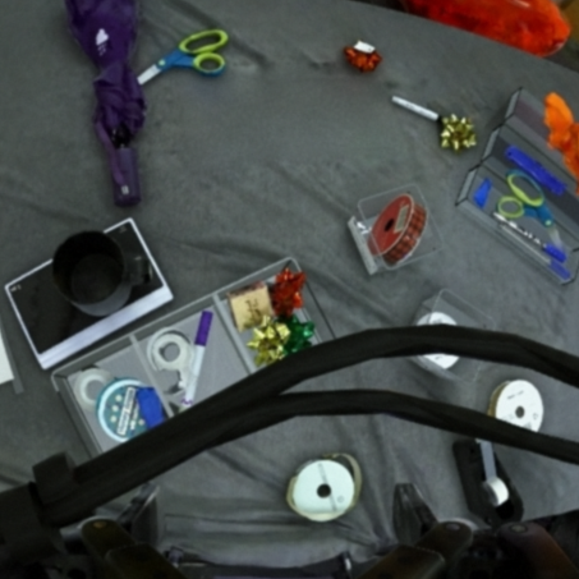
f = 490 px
Along the camera's viewing axis, the ribbon spool @ x=341, y=499 is 0.603 meters out.
Along the camera's viewing axis, the black mug @ x=100, y=283 is 0.561 meters out.
Along the camera's viewing axis, the clear tray @ x=571, y=214 is 0.765 meters out.
Along the camera's viewing axis, the surface at x=10, y=67 is 0.634 meters out.
Along the camera's viewing axis, the surface at x=263, y=27 is 0.744 meters out.
